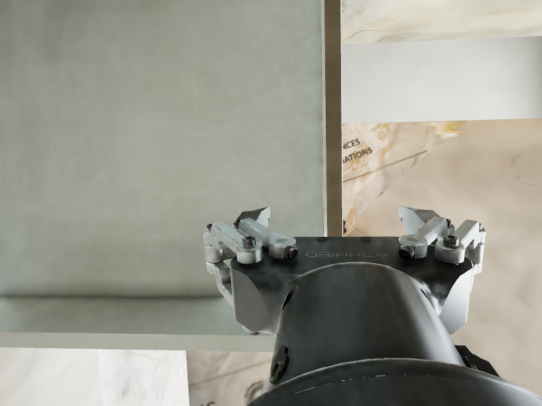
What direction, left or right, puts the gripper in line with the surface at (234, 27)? Left.
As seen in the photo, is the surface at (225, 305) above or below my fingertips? The surface at (225, 305) appears below the fingertips in the photo.
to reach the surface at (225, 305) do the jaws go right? no
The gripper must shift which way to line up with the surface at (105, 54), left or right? Left, that's it.
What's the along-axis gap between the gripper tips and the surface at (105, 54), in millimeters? I'd say 179mm.
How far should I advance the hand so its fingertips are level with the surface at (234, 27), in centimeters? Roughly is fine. Estimated 18cm.
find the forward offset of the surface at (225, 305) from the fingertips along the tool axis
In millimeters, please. The surface at (225, 305) is 111mm ahead.
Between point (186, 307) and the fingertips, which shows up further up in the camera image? The fingertips are further up in the camera image.
